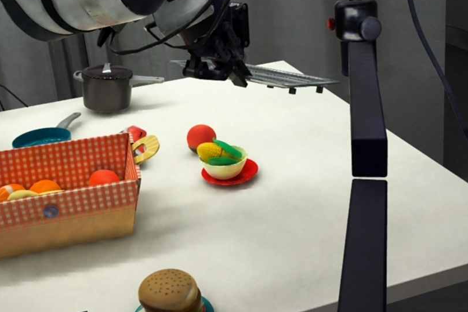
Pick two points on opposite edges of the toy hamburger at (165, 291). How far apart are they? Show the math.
Real span ~ 6.7 cm
Edge pixels: (138, 298), (196, 284)
Span in pixels = sqrt((196 - 138)**2 + (298 - 284)**2) = 60 px
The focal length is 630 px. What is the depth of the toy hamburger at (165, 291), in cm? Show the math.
Depth = focal length * real span / span in pixels = 630 * 6.7 / 60 = 70.3 cm
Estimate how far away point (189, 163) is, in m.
1.149
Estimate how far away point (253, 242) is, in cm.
89.7
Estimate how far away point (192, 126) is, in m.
1.311
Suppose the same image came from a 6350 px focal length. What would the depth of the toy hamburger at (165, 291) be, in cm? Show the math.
Depth = focal length * real span / span in pixels = 6350 * 6.7 / 60 = 709.1 cm
